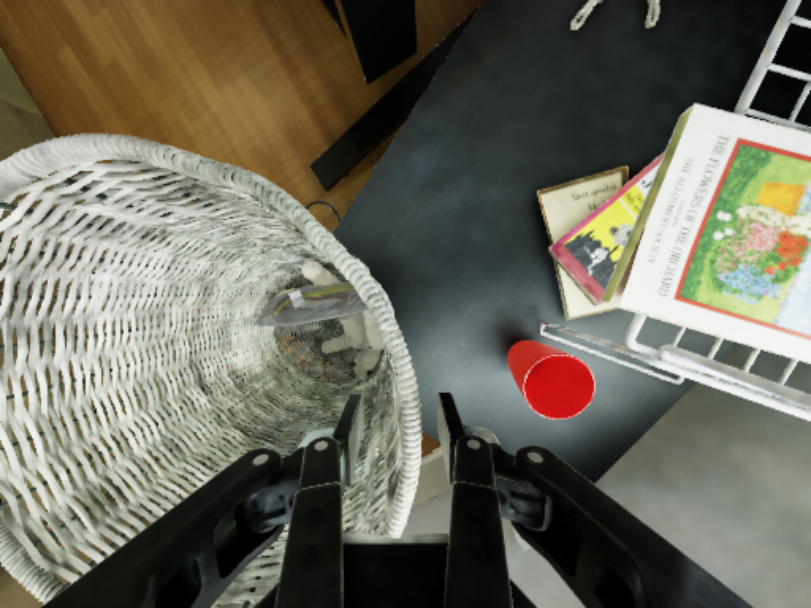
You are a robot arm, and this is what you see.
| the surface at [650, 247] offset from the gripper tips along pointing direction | 4.9 cm |
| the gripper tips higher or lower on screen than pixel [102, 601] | higher |
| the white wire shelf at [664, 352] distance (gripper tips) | 19.3 cm |
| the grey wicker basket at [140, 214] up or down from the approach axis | up |
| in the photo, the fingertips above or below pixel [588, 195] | below |
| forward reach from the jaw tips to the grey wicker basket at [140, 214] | 3.4 cm |
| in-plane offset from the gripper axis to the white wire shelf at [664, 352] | right: 18.6 cm, up: 1.3 cm |
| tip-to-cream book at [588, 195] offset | right: 23.8 cm, up: 16.1 cm, forward: 22.9 cm |
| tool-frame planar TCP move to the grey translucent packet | left: 10.3 cm, up: 2.7 cm |
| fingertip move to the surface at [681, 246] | right: 18.4 cm, up: 8.6 cm, forward: 4.8 cm |
